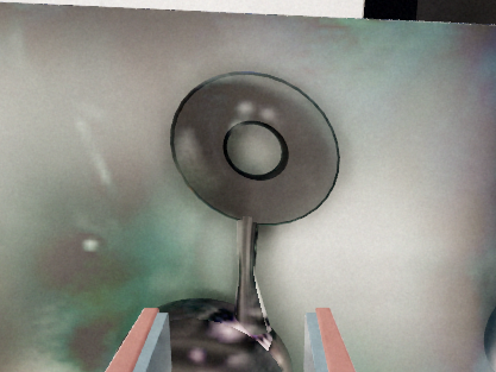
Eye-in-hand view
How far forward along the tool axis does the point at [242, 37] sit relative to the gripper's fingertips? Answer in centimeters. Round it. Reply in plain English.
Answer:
For the fingertips to be even with the point at [242, 37], the arm must advance 6 cm.
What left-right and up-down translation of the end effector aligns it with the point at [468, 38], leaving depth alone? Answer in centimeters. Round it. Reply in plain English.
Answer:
In its own frame, the gripper should go toward the point at [468, 38] by 9 cm to the right and 9 cm up.
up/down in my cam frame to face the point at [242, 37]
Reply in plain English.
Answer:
Seen from the hand camera, aiming at the point at [242, 37] calls for a shift up.
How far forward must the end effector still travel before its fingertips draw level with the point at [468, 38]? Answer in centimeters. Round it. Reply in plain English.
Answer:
The approach-axis offset between the TCP and the point at [468, 38] is 6 cm.
